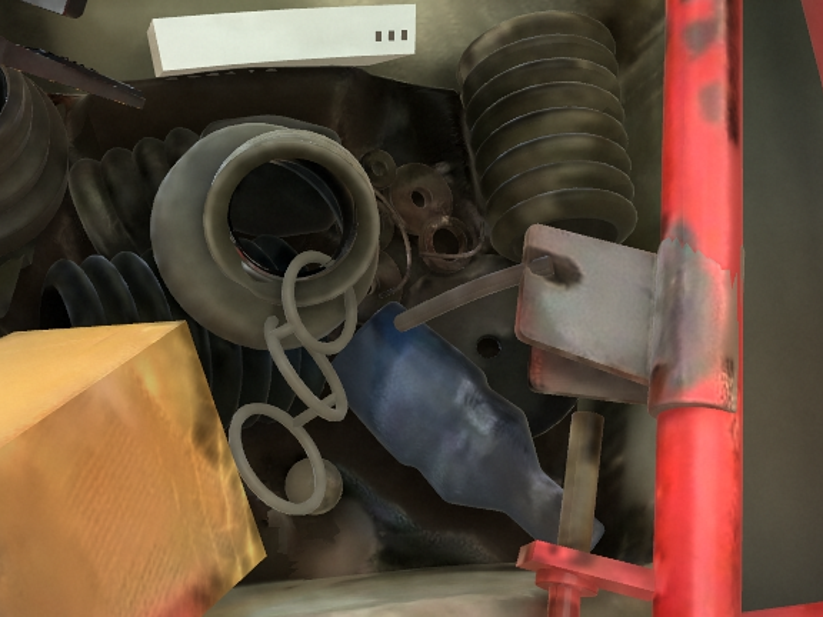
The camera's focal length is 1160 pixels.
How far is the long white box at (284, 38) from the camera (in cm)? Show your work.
True span ≈ 14.5 cm
Edges: (150, 46), (415, 32)
Span in pixels = sqrt((415 - 150)^2 + (46 - 32)^2) = 265 px
Distance from the camera = focal length * true span / span in pixels = 1160 * 14.5 / 265 = 63.5 cm
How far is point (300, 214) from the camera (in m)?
0.645
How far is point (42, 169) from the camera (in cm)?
63.6
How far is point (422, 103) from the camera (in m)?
0.714
